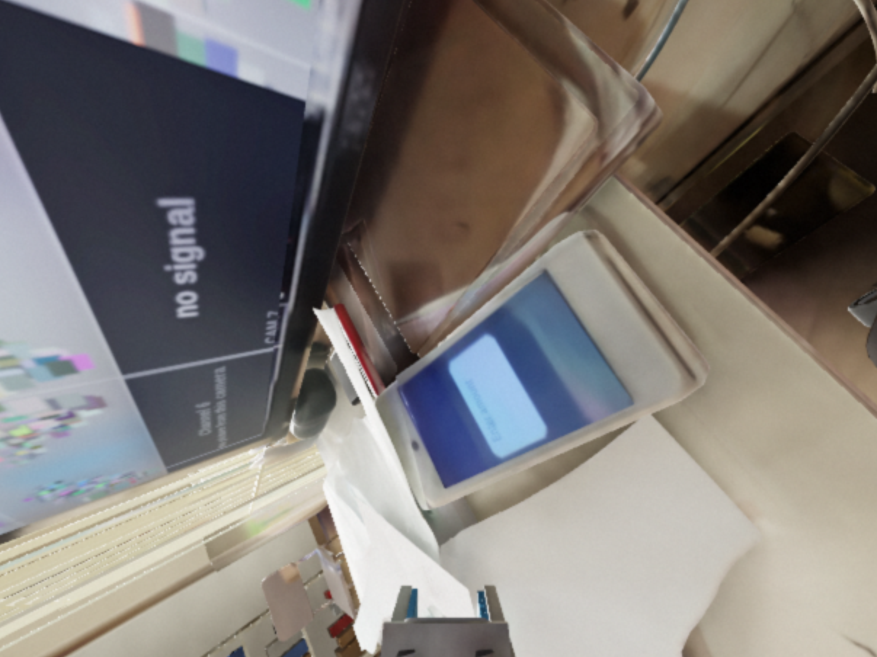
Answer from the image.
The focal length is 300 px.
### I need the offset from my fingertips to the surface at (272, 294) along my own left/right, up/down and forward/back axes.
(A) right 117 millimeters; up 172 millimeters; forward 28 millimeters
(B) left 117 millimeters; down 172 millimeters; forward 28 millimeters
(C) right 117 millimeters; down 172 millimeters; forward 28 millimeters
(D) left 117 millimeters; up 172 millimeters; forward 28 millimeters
D

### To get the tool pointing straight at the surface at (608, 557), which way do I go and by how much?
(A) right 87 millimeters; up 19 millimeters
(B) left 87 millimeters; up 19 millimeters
A

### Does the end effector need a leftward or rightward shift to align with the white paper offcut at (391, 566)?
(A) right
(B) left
B

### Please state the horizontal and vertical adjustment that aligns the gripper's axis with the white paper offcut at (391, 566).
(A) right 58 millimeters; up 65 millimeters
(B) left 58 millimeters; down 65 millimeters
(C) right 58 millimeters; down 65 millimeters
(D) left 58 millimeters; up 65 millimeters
B

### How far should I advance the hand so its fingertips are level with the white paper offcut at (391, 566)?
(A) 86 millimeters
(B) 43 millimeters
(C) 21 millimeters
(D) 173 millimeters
D

